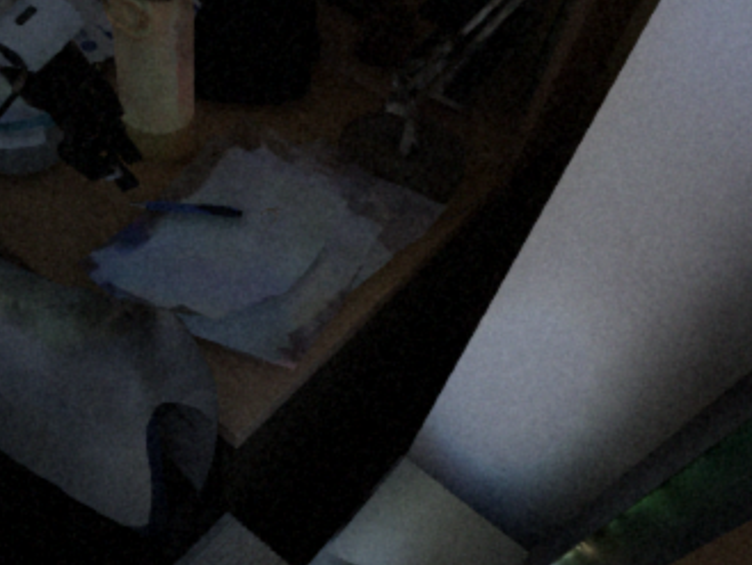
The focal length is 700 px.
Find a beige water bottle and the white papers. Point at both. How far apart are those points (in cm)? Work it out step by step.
Beige water bottle: pixel (165, 58), depth ~ 79.5 cm
White papers: pixel (170, 259), depth ~ 80.6 cm
Offset in the image plane ~ 22.5 cm
Depth offset = 80.6 - 79.5 = 1.1 cm
Total distance = sqrt(offset in the image plane**2 + depth offset**2) = sqrt(22.5**2 + 1.1**2) = 22.5 cm
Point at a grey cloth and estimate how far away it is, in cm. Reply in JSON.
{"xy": [51, 403], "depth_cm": 62.9}
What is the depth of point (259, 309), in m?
0.79
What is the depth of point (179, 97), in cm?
84.7
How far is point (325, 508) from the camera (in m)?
1.47
